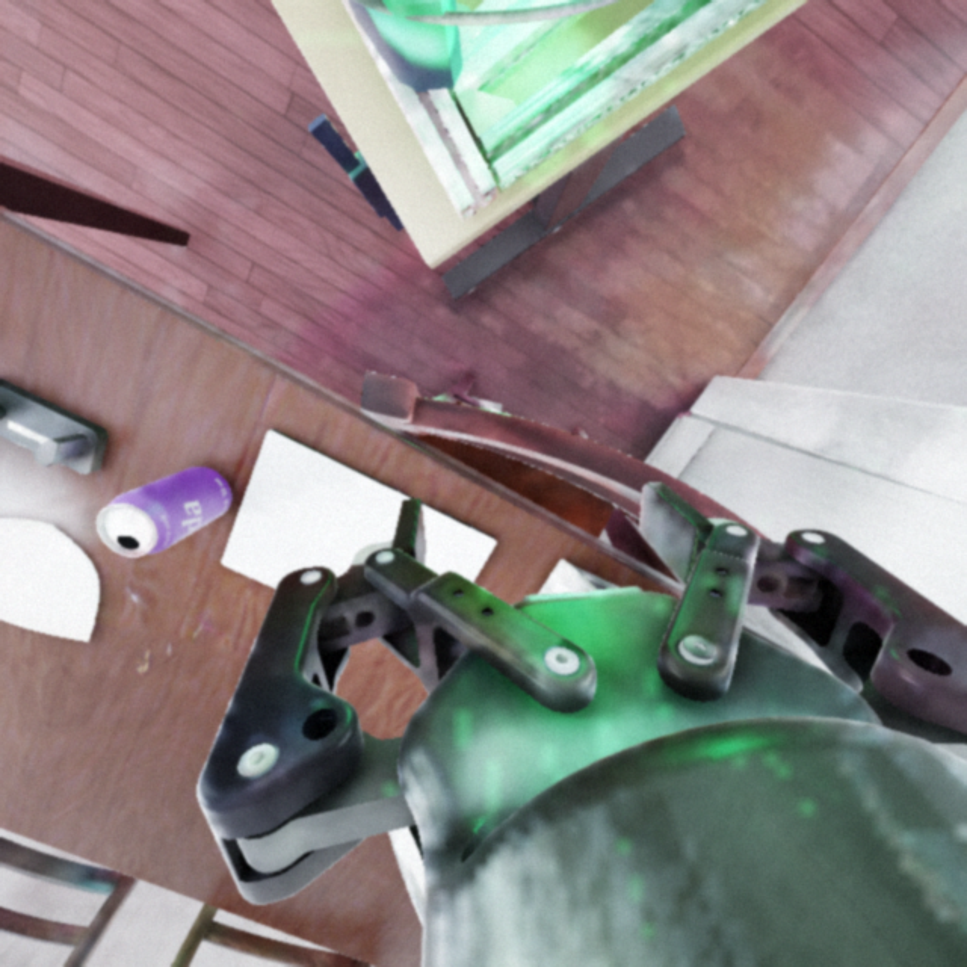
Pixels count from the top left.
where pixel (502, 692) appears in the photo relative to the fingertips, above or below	below
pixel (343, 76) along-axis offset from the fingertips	33.6 centimeters
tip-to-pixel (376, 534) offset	left by 12.5 centimeters / down by 18.7 centimeters / forward by 29.8 centimeters
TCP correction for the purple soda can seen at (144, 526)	left by 32.5 centimeters / down by 12.0 centimeters
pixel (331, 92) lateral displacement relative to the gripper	left by 12.6 centimeters
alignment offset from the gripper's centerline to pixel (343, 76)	left by 11.4 centimeters / up by 25.9 centimeters
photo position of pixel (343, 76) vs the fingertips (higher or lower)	higher
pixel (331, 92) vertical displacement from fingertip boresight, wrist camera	up by 24.8 centimeters
